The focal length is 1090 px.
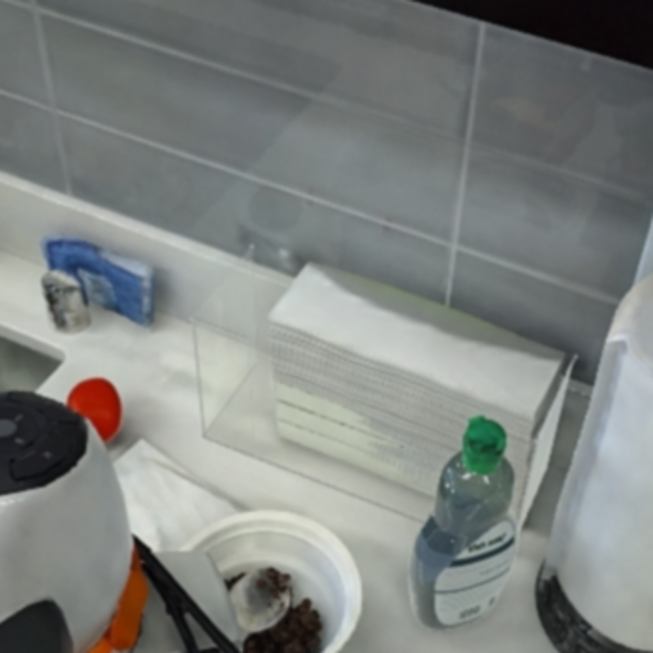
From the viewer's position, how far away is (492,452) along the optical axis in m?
0.729

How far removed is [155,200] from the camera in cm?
105.1

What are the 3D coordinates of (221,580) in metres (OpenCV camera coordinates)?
(-0.056, 0.135, 0.578)

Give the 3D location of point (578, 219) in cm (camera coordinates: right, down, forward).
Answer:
(19.5, -8.3, 83.1)

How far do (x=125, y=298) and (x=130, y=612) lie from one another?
2.062ft

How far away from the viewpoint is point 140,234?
1074mm

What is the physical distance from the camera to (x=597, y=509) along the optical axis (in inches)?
29.82

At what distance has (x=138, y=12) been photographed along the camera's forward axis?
0.910 m

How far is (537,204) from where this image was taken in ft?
2.758

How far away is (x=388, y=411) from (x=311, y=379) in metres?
0.074

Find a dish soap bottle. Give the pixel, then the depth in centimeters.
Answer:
(465, 571), 81.0 centimeters

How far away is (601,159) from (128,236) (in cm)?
49.5

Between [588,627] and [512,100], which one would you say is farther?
[588,627]

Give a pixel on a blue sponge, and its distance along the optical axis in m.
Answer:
(121, 275), 1.091 m

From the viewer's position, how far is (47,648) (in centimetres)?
43.6

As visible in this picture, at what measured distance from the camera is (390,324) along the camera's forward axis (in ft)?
2.923

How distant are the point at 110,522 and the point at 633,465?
0.378 meters

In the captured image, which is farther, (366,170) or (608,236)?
(366,170)

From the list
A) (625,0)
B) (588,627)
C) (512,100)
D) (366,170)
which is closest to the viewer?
(625,0)
